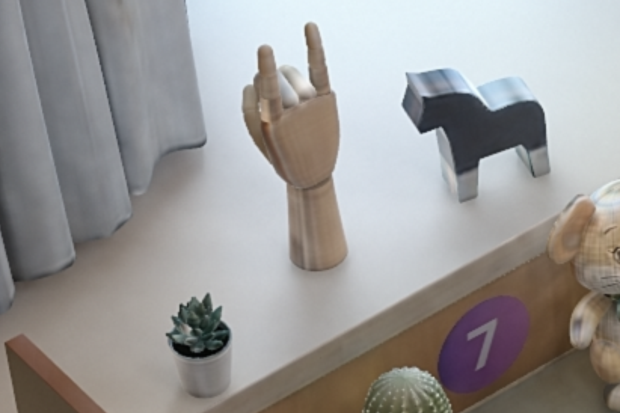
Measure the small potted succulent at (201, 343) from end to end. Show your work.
Physical size: about 10.0 cm
Endpoints: (187, 301), (218, 394)
Size in the image = sqrt((218 - 187)^2 + (394 - 301)^2) = 98 px
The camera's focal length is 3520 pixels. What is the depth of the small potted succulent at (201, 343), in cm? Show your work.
Depth = focal length * physical size / size in the image = 3520 * 10.0 / 98 = 359.2 cm
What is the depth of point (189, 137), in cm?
365.2
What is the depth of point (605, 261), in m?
3.545
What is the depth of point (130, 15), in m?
3.493
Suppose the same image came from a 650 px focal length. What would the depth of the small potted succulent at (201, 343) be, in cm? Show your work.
Depth = focal length * physical size / size in the image = 650 * 10.0 / 98 = 66.3 cm
